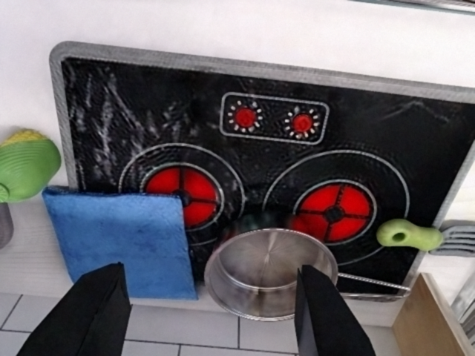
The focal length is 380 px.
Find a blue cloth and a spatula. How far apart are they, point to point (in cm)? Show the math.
Blue cloth: at (139, 222), depth ~ 27.8 cm
Spatula: at (421, 241), depth ~ 27.4 cm
Gap in the image plane ~ 20.7 cm
Depth gap = 27.8 - 27.4 = 0.4 cm
Total distance = sqrt(gap in the image plane**2 + depth gap**2) = sqrt(20.7**2 + 0.4**2) = 20.7 cm
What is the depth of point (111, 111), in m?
0.24
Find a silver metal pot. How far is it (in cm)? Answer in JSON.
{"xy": [252, 287], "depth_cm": 32.0}
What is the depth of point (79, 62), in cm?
22.2
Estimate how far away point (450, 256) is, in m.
0.30
